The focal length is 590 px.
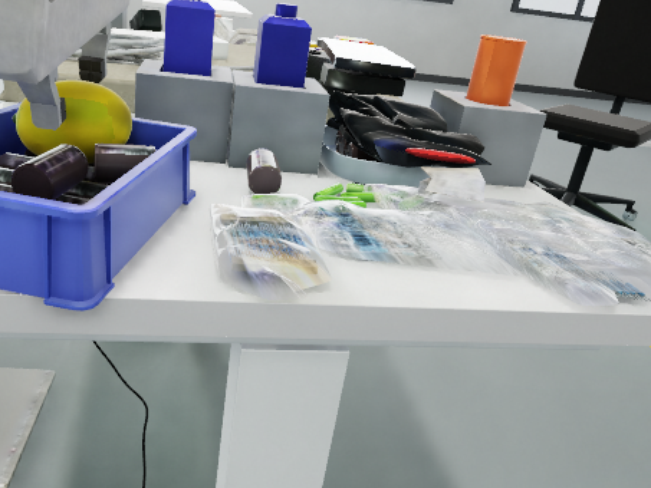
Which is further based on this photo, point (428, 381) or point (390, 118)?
point (428, 381)

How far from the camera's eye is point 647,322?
16.41 inches

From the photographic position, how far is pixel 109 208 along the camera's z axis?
31.1 centimetres

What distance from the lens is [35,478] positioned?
110.0cm

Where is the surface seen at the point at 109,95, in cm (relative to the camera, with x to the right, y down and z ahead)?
(-15.6, -10.8, 41.5)

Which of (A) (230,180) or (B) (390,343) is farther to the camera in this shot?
(A) (230,180)

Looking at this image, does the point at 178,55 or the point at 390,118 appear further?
the point at 390,118

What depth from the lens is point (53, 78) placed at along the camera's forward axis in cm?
35.1

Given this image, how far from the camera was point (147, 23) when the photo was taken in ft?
3.266

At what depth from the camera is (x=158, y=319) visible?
0.336m

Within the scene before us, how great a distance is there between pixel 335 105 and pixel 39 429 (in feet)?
3.276

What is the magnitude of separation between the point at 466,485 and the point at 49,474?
0.855 meters

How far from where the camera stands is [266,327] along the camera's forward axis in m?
0.354

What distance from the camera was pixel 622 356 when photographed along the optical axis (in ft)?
6.254

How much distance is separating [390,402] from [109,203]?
1.296m

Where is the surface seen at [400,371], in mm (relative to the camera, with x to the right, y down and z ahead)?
(201, 345, 1635)

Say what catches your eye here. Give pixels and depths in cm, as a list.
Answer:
- orange cylinder (492, 86): 62.4 cm
- blue bottle (275, 66): 55.9 cm
- clear bag (382, 241): 42.5 cm

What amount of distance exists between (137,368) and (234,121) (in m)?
1.070
